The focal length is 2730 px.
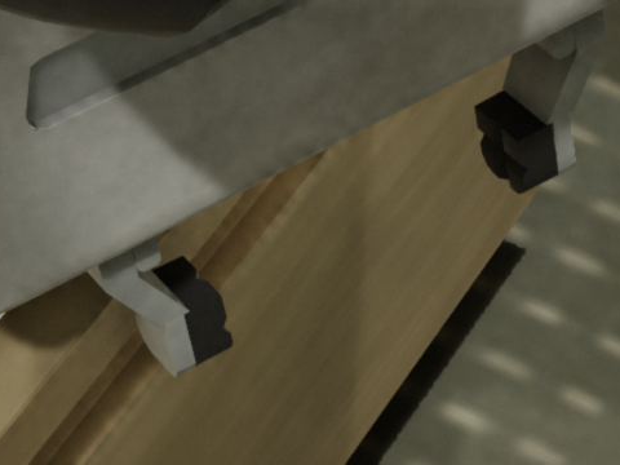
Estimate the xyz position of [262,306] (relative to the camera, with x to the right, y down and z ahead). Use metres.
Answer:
(-0.012, 0.019, 0.690)

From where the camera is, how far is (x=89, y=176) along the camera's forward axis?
0.542 meters

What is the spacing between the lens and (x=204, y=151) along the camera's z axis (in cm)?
55.4

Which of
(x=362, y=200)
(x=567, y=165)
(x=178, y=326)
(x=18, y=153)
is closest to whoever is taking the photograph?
(x=18, y=153)

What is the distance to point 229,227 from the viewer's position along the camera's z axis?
0.665 meters

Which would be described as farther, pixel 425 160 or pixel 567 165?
pixel 425 160

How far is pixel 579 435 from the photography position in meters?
0.863

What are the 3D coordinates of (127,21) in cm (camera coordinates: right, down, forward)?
(-2.6, -2.9, 38.2)

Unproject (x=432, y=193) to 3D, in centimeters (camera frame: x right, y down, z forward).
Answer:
(3.5, -1.1, 78.1)

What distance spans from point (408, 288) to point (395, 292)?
1.1 cm

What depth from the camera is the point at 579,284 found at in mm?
902

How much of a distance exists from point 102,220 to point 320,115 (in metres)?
0.052

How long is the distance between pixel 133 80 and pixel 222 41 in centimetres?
2.0

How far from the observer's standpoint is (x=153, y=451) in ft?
2.170

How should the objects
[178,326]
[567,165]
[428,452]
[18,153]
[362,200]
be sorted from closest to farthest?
[18,153], [178,326], [567,165], [362,200], [428,452]

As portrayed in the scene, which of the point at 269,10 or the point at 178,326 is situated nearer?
the point at 269,10

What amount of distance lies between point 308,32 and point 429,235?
25.0 centimetres

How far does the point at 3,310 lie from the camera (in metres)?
0.549

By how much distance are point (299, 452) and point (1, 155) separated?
0.851 ft

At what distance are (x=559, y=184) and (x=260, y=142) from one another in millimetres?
382

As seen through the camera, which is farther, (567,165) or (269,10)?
(567,165)

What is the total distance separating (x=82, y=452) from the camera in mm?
624

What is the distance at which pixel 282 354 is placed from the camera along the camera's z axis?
720 mm
